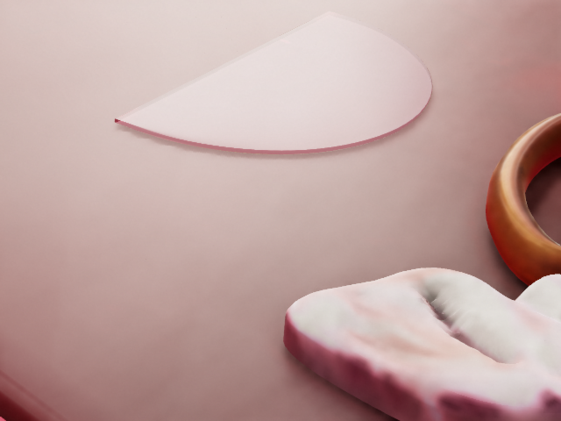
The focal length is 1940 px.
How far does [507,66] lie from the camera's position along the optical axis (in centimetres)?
54.5

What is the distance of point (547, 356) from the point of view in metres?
0.381

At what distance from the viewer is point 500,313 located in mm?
395

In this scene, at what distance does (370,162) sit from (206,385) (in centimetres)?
11.2

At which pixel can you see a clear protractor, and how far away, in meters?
[251,110], 0.502 meters

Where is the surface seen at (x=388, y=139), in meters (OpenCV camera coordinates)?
(0.028, -0.018, 0.497)

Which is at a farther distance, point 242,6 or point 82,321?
point 242,6

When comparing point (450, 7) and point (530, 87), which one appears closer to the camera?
point (530, 87)

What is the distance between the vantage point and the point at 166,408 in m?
0.381

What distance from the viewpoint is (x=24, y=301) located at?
41.3 centimetres

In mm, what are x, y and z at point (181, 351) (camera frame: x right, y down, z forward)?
(-20, 29, 400)

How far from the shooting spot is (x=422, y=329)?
0.391 metres

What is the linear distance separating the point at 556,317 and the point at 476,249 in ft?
0.181

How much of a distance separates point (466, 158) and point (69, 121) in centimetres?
10.1

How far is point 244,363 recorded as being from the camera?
398 mm

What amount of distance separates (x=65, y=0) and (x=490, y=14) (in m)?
0.126

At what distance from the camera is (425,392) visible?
0.377 meters

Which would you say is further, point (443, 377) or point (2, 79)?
point (2, 79)
